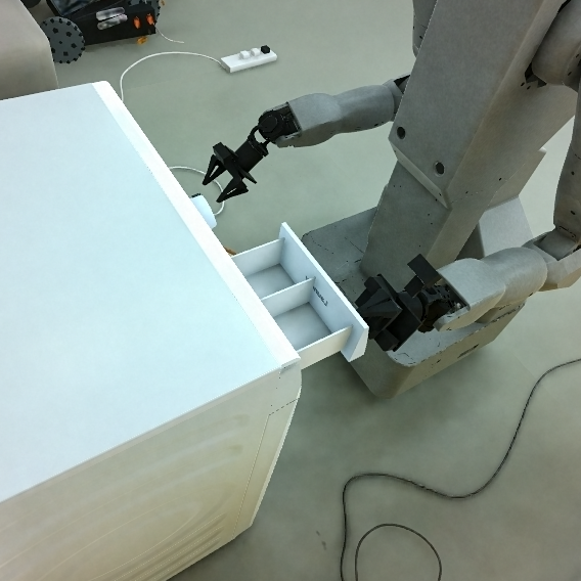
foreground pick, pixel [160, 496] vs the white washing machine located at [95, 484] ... The white washing machine located at [95, 484].
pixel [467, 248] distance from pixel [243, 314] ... 3 feet.
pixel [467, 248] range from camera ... 5 feet.
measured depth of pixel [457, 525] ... 5 feet.
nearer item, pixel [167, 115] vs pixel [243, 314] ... Pixel [243, 314].
